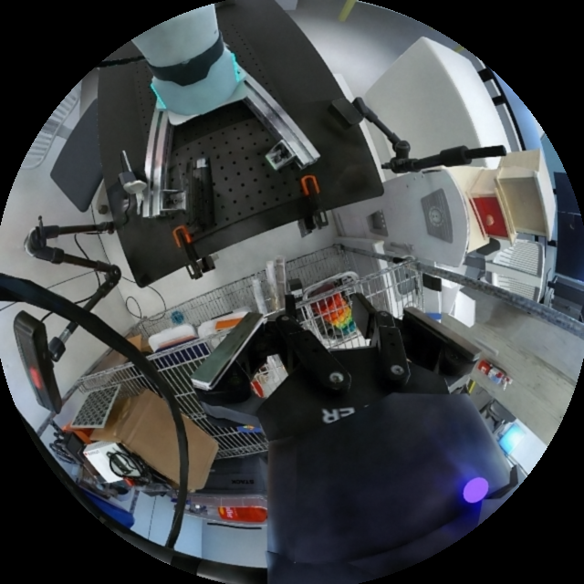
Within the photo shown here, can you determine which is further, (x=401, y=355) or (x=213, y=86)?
(x=213, y=86)

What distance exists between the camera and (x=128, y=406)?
17.43 inches

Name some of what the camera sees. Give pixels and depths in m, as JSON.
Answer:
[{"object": "white carton", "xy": [118, 446], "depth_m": 0.298}, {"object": "grey perforated panel", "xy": [95, 416], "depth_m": 0.317}]

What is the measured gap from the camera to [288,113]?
0.322 m

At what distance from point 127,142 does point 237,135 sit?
276 millimetres

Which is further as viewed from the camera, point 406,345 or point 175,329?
point 175,329

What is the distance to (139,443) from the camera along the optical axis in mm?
341

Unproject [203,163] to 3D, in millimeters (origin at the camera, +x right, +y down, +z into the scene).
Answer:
(-171, -249, 322)

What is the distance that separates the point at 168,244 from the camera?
14.36 inches

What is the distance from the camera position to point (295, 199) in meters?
0.370

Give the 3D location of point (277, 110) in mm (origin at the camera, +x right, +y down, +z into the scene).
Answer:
(-26, -334, 276)

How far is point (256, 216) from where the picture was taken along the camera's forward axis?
380mm

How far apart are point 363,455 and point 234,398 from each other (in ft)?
0.181

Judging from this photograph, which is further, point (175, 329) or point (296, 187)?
point (175, 329)

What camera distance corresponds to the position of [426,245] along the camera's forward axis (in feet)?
1.610

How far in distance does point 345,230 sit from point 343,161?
702 mm

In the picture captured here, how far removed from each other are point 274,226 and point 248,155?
155 millimetres

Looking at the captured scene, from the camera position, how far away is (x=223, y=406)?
7.0cm
